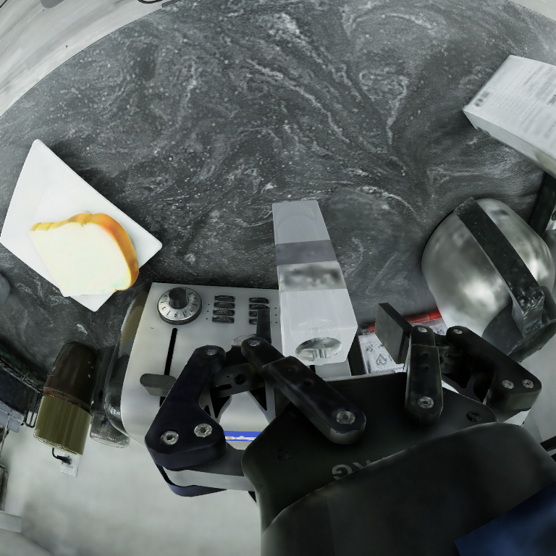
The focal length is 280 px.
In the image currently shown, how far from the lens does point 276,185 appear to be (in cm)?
25.2

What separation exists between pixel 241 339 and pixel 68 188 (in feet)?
0.81

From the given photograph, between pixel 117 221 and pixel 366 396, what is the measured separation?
0.27 meters

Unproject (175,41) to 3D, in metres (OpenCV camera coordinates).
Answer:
(-0.080, -0.185, 0.149)

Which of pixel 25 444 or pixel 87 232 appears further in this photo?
pixel 25 444

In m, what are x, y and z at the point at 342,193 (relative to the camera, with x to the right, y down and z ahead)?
(0.064, -0.084, 0.261)

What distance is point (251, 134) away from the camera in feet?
0.70

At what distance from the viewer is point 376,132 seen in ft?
0.71

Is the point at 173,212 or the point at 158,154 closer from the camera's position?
the point at 158,154

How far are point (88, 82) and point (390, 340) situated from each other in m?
0.31

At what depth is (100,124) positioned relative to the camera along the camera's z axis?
0.19m

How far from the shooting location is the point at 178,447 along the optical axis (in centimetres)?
6.2

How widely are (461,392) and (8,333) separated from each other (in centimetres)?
78.8

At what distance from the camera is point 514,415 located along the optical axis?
0.07 metres

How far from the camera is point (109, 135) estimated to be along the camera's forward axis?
0.20 meters

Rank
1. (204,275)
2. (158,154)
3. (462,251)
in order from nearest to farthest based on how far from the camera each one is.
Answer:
(158,154) → (462,251) → (204,275)

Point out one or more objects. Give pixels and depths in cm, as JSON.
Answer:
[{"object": "bread slice", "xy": [76, 253], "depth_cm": 25.0}, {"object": "white square plate", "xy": [63, 190], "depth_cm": 21.9}, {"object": "translucent rectangular container", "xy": [320, 301], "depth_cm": 17.3}, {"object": "black dish rack", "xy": [17, 390], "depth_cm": 43.3}, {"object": "dark brown canister", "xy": [81, 368], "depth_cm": 40.5}]

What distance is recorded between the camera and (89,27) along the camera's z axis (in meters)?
0.56
